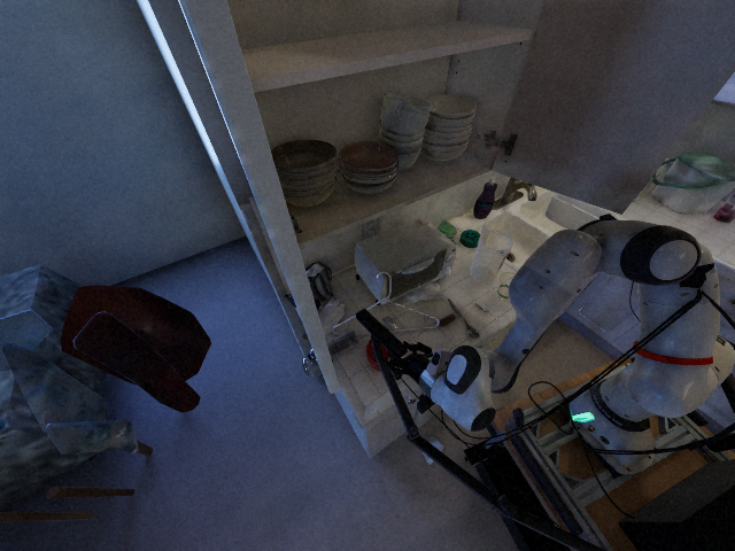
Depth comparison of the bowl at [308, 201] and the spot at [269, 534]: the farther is the spot at [269, 534].
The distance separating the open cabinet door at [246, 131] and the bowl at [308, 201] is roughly 606 mm.
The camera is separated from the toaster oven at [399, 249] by 1095 mm.
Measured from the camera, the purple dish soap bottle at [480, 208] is 1470 mm away.
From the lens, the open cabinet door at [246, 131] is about 152 mm away.
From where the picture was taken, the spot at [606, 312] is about 1798 mm away.
